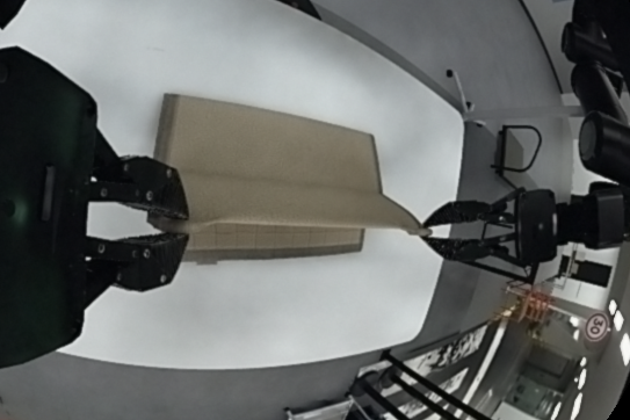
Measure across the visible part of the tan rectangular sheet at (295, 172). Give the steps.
True span ≈ 21.0 cm
Endpoints: (282, 258), (304, 117)
Span in pixels = √((304 − 282)² + (258 − 117)²) = 143 px
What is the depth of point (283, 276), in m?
0.409
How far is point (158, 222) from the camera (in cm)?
18.7
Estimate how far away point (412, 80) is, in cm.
49.6
